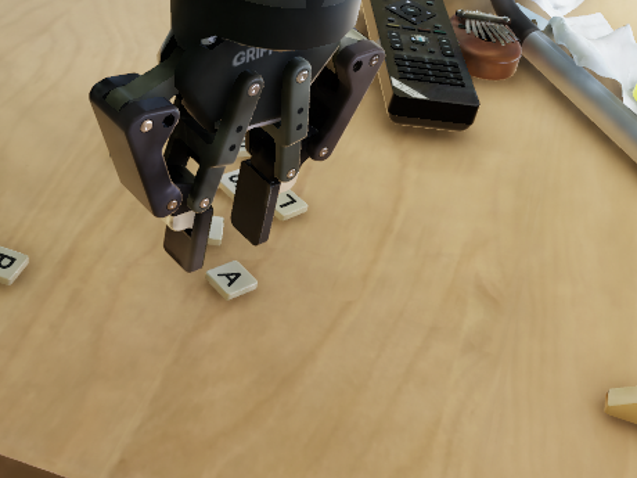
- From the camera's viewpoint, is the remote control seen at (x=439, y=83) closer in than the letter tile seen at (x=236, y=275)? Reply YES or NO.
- NO
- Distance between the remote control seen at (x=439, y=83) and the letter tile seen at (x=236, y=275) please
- roughly 208 millimetres
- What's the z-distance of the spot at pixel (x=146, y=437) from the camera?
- roughly 421 millimetres
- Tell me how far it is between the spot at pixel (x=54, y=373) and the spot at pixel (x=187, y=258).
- roughly 75 millimetres
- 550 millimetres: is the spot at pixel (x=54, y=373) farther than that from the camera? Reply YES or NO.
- NO
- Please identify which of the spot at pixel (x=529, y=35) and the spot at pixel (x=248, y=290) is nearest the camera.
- the spot at pixel (x=248, y=290)
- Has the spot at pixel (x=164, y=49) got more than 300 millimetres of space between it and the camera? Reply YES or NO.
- YES
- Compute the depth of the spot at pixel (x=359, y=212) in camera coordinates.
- roughly 561 millimetres
